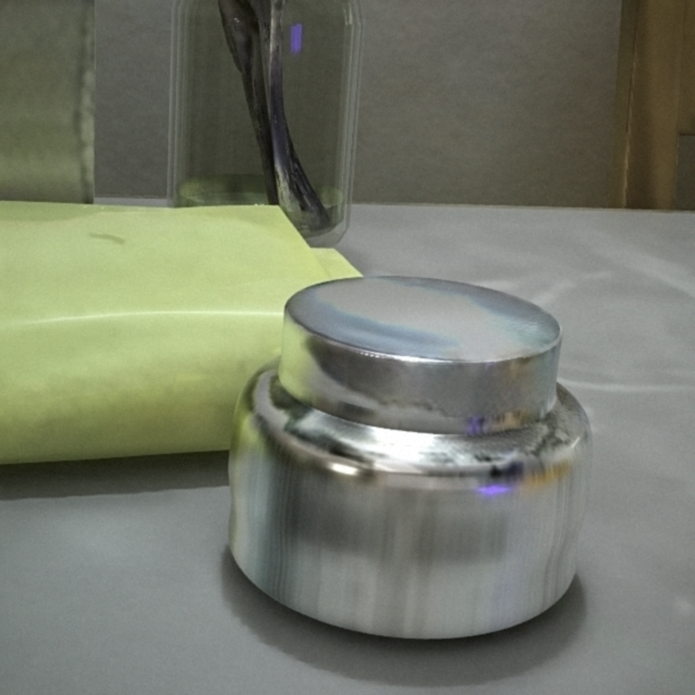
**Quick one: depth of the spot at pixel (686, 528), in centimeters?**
32.3

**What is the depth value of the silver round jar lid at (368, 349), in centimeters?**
25.3

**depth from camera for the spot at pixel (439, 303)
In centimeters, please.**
28.6

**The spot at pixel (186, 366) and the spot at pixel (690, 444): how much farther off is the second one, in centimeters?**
5.1

